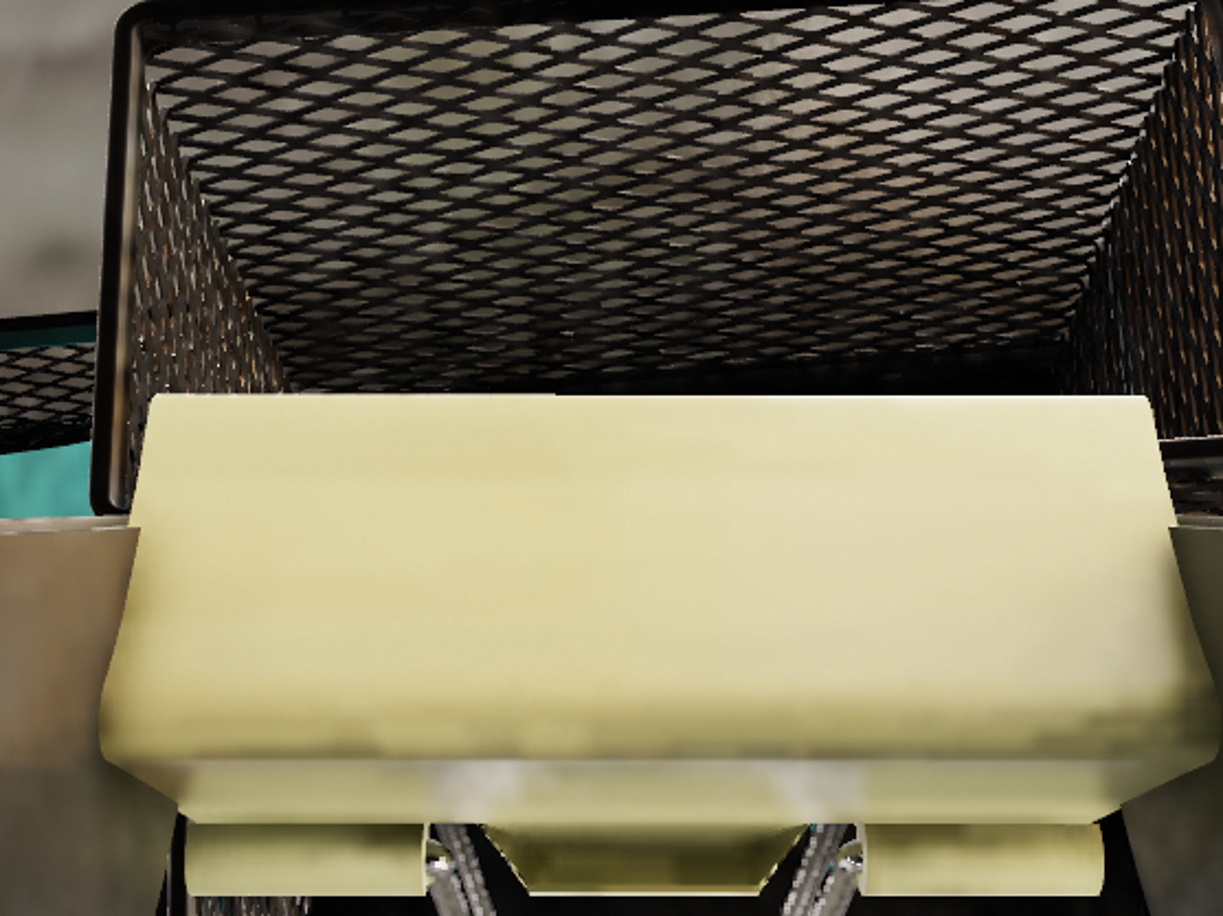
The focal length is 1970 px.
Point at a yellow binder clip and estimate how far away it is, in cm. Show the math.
Location: (811, 559)
Edges: (111, 655), (1203, 655)
Size in pixels = 1203 - 111 = 1092 px
Actual size ~ 4.8 cm
Depth = focal length * actual size / size in pixels = 1970 * 4.8 / 1092 = 8.7 cm
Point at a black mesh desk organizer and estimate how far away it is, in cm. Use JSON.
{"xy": [1147, 293], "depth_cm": 21.3}
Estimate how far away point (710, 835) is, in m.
0.108
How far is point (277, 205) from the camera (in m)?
0.213
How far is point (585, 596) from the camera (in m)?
0.089
